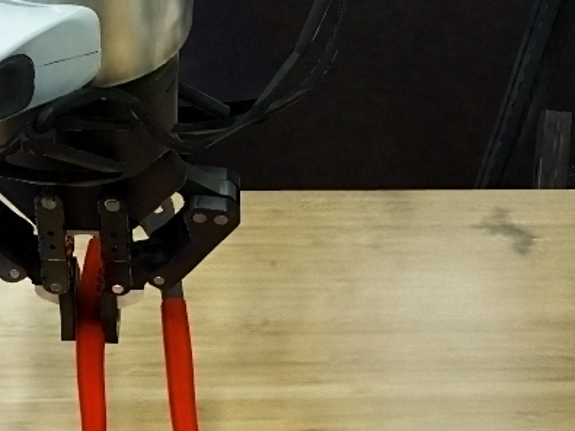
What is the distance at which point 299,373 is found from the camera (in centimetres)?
68.0

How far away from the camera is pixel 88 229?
511mm

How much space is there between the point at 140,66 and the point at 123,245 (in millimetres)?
114

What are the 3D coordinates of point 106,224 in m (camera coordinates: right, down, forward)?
(-0.075, 0.004, 0.499)

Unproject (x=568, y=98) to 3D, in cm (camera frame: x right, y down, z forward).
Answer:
(46.7, -19.6, 204.8)

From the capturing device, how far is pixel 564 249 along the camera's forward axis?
2.492ft

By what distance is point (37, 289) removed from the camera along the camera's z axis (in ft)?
1.782

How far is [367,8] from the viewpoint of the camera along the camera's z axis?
216.0 centimetres

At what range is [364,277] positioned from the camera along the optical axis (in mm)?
730

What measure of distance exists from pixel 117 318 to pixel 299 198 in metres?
0.228

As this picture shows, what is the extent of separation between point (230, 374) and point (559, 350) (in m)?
0.191

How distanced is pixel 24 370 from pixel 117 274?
0.539ft

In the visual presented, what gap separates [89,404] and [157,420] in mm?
122

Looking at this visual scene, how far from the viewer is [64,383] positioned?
0.660m

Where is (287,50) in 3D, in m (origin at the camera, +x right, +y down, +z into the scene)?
(0.000, -0.281, 2.065)

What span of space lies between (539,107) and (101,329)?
113.4cm

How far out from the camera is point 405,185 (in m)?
1.880

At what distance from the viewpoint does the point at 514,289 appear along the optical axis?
735 mm
